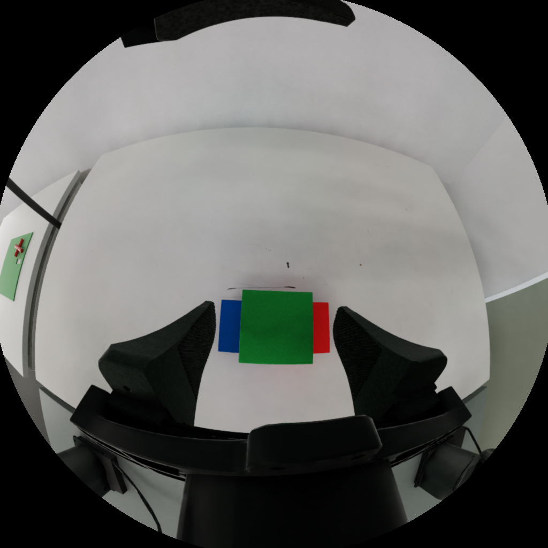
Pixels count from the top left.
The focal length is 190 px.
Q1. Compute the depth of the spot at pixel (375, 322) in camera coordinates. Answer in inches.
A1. 9.0

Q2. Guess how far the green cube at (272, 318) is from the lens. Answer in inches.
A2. 4.9

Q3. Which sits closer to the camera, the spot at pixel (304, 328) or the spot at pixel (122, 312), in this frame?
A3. spot at pixel (304, 328)

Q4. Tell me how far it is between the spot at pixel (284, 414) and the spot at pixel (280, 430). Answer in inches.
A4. 8.5

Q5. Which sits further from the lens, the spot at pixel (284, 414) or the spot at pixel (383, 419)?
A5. spot at pixel (284, 414)

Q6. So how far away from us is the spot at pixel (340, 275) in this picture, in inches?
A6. 9.7

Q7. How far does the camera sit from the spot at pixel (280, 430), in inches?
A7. 0.8

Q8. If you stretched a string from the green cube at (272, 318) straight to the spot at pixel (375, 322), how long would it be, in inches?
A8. 6.8

